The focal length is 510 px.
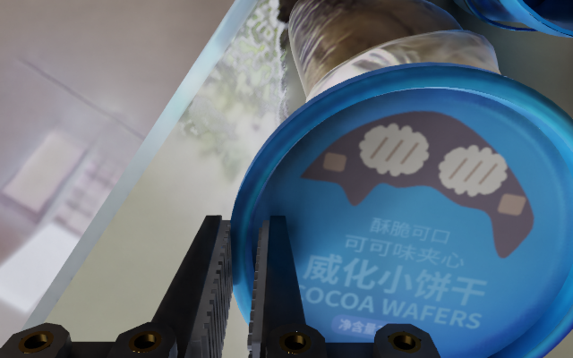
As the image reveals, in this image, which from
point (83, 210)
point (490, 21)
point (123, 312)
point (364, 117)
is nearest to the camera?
point (364, 117)

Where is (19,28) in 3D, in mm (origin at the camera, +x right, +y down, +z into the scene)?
(-569, -321, 1087)

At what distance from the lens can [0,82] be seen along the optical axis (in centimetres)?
111.8

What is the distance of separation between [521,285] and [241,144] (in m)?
0.246

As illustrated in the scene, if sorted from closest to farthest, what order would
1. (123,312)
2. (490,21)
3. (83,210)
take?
(490,21) < (123,312) < (83,210)

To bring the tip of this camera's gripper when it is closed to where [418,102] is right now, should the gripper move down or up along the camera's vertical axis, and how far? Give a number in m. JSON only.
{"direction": "up", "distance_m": 0.044}

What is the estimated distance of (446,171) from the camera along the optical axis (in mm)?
150

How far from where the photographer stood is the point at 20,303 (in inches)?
50.05

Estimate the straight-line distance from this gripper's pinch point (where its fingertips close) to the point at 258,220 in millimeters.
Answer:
11

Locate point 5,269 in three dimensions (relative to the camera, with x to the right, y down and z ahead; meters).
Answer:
(-0.684, 0.222, 1.245)

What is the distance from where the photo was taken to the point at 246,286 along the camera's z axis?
15.8 centimetres

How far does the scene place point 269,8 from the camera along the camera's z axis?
350mm

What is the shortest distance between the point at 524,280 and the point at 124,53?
1078mm

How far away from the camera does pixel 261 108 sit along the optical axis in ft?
1.211

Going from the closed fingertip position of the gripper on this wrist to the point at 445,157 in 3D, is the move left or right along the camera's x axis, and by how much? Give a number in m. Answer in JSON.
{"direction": "right", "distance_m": 0.059}

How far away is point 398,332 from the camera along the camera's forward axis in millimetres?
97

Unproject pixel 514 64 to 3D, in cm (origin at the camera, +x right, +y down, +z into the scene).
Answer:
(16.2, -8.1, 36.3)

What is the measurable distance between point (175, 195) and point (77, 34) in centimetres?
85.7

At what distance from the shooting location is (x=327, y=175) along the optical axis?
151 mm

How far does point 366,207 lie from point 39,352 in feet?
0.314

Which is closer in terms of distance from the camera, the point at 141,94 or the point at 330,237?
the point at 330,237

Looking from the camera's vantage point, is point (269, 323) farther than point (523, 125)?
No

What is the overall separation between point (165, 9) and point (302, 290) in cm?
103.1

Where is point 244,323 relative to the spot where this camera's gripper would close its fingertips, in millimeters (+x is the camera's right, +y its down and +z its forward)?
(-22, 96, 264)

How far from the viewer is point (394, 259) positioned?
6.35 inches

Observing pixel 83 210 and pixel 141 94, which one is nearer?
pixel 141 94

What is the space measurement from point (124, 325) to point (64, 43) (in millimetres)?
866
